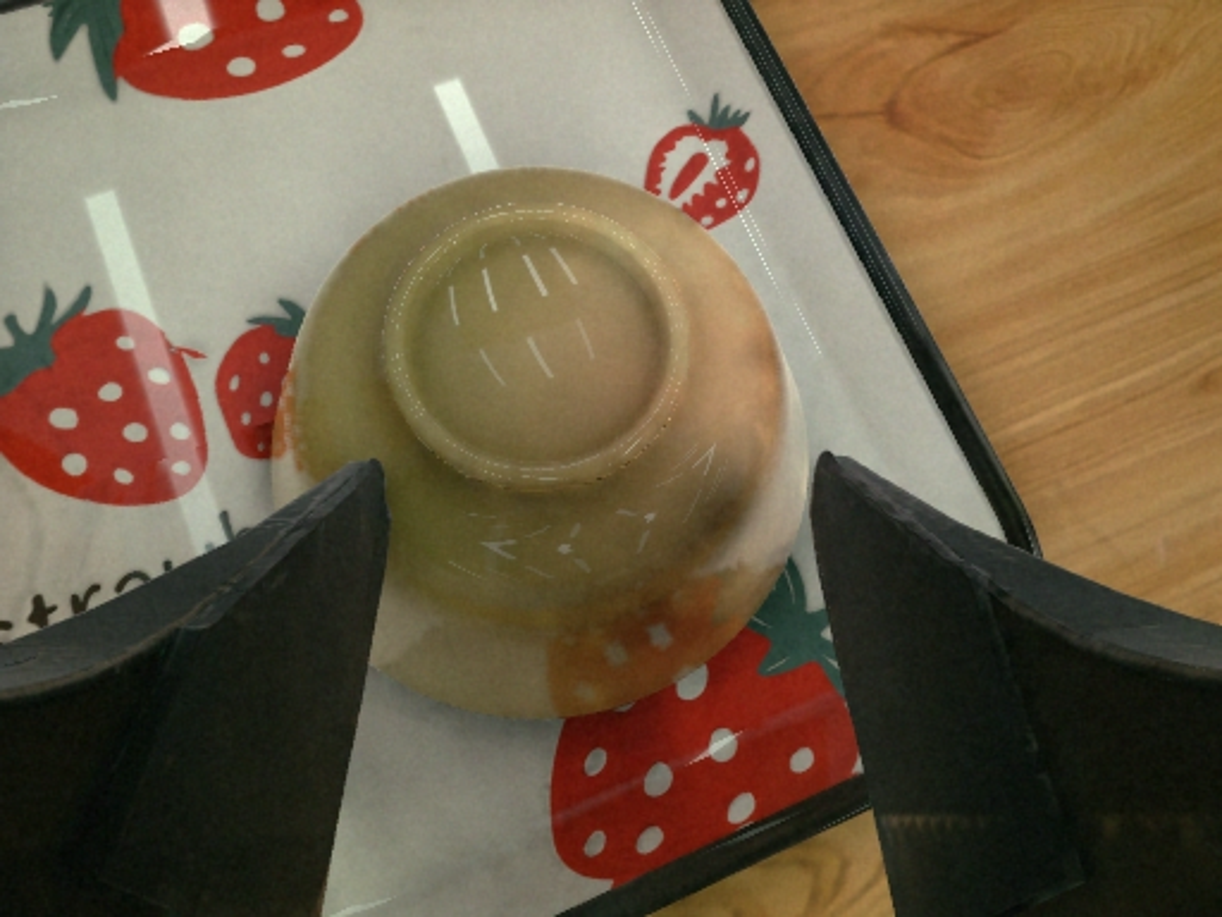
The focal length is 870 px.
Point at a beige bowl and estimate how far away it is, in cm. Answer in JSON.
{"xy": [583, 321], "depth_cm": 15.9}
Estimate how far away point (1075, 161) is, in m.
0.254
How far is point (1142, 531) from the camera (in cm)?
22.3
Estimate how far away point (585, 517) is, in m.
0.153
